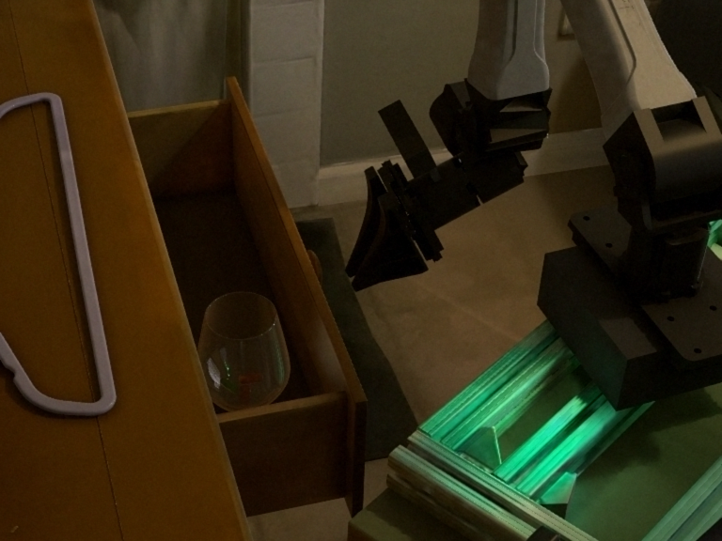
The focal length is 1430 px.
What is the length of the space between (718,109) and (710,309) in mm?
1213

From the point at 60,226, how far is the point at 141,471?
11.53 inches

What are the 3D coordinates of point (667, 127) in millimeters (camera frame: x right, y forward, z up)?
(240, 1120, 112)

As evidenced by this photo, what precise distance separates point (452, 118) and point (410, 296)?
1070 millimetres

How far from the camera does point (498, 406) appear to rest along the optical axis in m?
1.16

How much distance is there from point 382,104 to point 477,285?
14.76 inches

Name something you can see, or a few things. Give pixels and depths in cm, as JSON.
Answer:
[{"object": "hanger", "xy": [13, 363], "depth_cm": 107.7}]

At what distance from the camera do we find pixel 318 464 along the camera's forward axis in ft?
4.26

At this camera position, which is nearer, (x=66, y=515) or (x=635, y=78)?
(x=66, y=515)

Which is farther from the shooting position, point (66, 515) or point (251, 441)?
point (251, 441)

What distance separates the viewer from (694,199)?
1.16 meters

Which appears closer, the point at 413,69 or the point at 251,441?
the point at 251,441

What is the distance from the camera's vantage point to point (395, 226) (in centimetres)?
142.3

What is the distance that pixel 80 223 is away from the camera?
3.976 ft

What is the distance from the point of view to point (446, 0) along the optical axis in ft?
8.22

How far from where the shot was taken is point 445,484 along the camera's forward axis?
1095 millimetres

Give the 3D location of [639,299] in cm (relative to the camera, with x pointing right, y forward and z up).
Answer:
(22.7, 116.6, -2.3)

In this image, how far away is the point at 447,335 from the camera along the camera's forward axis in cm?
243.4
